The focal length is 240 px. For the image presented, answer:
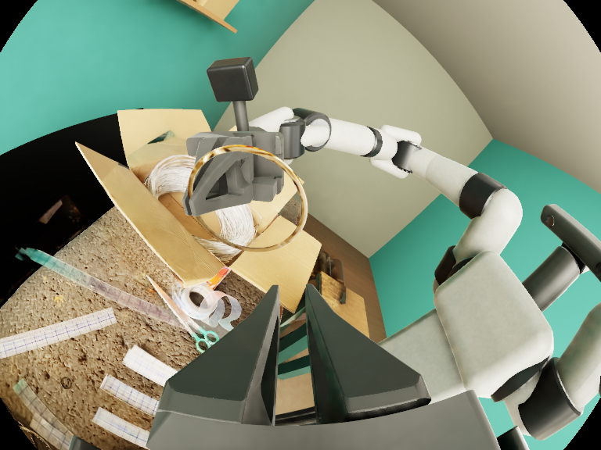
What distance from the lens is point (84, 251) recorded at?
0.306m

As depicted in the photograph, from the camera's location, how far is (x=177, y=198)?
57.1 cm

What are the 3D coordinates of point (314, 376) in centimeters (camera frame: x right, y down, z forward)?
(0.6, 6.2, 8.4)

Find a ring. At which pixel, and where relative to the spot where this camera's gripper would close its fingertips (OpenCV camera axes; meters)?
(278,162), offset (-0.009, -0.073, 0.030)

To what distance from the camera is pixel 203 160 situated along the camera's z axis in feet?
0.486

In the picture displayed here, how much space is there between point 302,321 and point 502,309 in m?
1.790

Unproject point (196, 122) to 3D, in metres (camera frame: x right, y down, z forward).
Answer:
(-0.297, -0.293, 0.592)

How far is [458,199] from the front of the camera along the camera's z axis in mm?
371

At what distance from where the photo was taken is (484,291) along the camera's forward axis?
0.804 feet

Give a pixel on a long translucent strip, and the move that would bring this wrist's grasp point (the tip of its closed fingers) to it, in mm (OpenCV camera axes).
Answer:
(170, 316), offset (-227, 129, 244)

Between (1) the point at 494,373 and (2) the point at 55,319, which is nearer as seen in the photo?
(1) the point at 494,373

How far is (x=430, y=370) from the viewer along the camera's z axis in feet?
0.878

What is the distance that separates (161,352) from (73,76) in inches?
39.36

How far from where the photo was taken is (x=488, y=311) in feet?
0.735

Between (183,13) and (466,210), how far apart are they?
141.4 cm

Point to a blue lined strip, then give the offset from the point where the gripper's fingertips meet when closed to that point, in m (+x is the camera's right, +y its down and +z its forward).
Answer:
[120, 425], offset (-0.240, 0.238, 0.058)

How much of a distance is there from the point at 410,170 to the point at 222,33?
1.631 meters

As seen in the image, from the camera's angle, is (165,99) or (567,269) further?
(165,99)

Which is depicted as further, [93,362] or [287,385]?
[287,385]

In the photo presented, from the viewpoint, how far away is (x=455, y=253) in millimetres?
372
